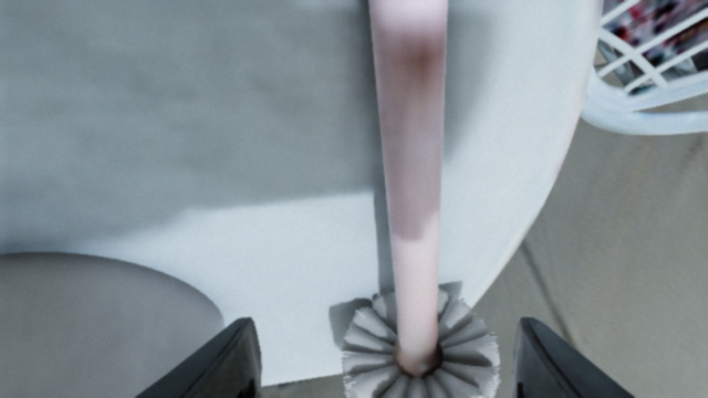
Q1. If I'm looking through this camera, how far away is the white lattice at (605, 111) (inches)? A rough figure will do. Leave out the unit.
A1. 11

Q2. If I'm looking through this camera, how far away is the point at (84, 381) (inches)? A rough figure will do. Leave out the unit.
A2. 6

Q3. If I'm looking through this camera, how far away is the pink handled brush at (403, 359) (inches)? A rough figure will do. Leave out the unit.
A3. 8

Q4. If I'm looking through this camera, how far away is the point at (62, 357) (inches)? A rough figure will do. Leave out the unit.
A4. 6

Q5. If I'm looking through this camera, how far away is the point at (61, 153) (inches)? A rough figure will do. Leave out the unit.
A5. 6

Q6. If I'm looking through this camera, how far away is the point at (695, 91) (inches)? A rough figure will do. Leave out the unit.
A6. 11

